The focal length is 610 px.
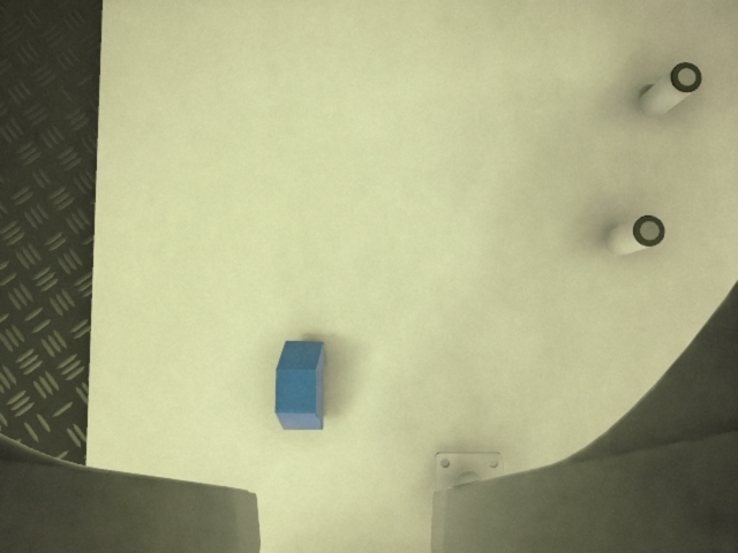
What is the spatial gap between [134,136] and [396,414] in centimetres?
10.5

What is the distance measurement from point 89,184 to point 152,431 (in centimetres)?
7.3

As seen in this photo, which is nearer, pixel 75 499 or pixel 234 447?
pixel 75 499

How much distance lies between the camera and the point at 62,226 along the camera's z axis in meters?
0.176

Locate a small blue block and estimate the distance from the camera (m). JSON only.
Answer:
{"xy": [299, 381], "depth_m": 0.138}

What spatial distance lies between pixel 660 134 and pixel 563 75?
31mm

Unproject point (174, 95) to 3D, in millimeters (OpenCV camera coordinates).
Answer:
(-54, -51, 172)

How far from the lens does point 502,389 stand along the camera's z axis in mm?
163

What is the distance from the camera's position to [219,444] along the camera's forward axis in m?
0.162

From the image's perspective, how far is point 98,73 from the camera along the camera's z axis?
180 mm

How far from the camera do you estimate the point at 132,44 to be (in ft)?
0.568

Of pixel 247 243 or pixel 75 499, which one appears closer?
pixel 75 499

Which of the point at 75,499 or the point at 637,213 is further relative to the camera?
the point at 637,213

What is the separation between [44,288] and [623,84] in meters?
0.173

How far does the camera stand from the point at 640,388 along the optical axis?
0.534ft

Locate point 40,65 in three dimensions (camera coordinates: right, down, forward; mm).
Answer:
(-97, -62, 181)

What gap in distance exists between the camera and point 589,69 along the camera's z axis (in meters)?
0.171

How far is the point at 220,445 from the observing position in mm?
162
